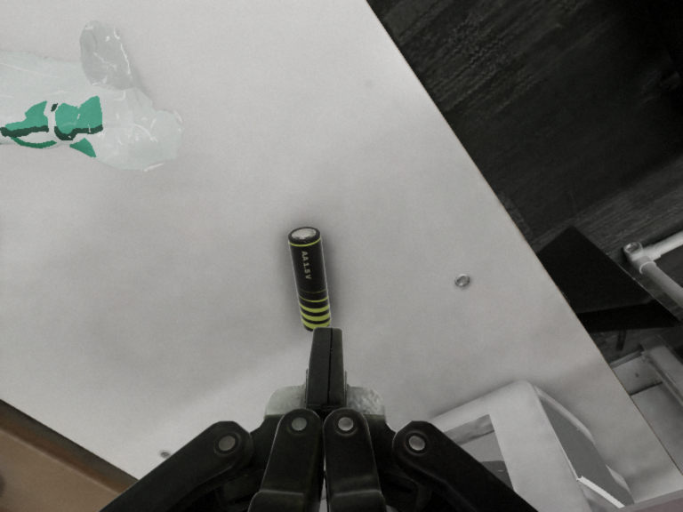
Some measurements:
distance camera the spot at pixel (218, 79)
15.2 cm.
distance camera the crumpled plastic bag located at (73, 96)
13.5 cm.
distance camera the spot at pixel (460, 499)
9.3 cm.
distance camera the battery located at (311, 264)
17.5 cm.
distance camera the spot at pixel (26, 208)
18.1 cm.
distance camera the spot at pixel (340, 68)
14.9 cm.
